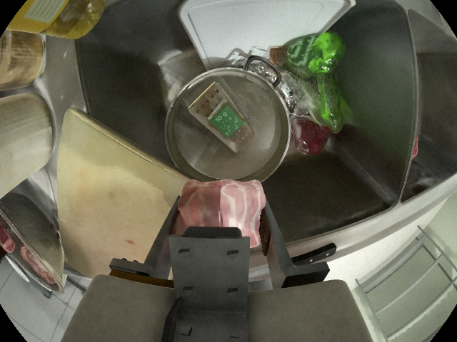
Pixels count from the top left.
planar fingertip move to the rectangular beige box at 236,142 = 24 millimetres right, 0 millimetres up
gripper approach distance the surface at 147,200 = 24 millimetres
the surface at 373,117 fingertip range = 367 millimetres
the surface at 106,187 left or right of hand = left
the rectangular beige box at 236,142 forward distance from tips along the gripper's pointing direction = 228 millimetres
fingers to the surface at 106,187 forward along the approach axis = 22 millimetres
the surface at 147,200 sideways correction = 86 millimetres left
